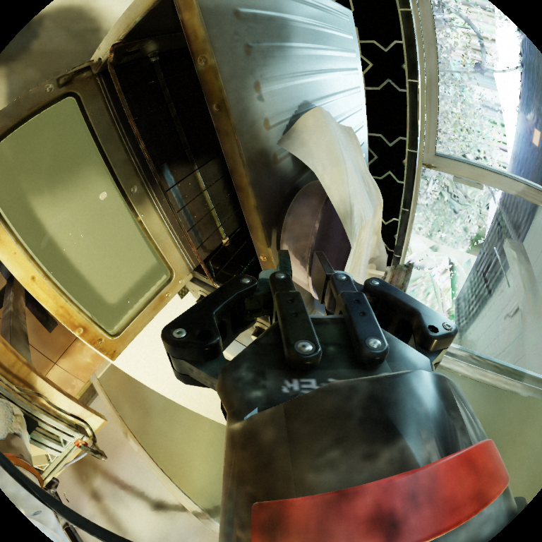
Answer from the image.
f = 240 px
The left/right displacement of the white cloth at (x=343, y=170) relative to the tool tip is 1.2 inches right.
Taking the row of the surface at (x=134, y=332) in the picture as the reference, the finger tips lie above it.
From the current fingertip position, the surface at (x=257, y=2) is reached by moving 1.2 inches left, 7.9 inches up and 0.4 inches forward.
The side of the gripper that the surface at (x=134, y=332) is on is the left.
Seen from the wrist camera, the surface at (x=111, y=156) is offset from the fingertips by 7.9 inches left.
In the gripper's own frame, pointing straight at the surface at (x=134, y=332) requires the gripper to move down.
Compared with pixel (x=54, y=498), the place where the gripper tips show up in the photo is higher.
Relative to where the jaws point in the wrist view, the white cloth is 2.6 inches up.
